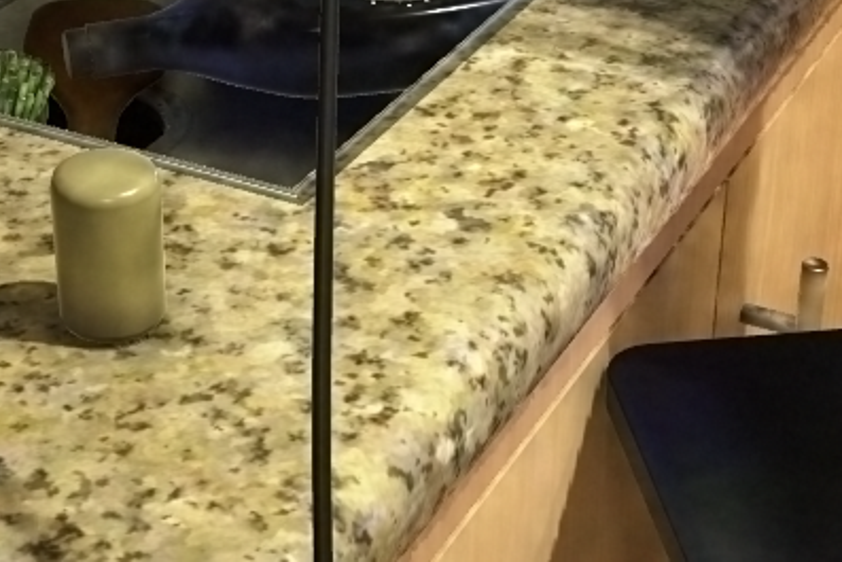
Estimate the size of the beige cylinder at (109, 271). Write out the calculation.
True span ≈ 5.3 cm
Edges: (102, 148), (114, 343)
Apparent span = √((114 - 102)² + (343 - 148)²) = 195 px
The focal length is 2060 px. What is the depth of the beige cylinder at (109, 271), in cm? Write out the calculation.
Depth = focal length × true span / apparent span = 2060 × 5.3 / 195 = 56.0 cm
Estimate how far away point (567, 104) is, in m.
0.70
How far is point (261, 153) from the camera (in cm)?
100.3
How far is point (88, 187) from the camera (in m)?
0.54
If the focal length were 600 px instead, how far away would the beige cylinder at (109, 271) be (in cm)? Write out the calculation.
Depth = focal length × true span / apparent span = 600 × 5.3 / 195 = 16.3 cm
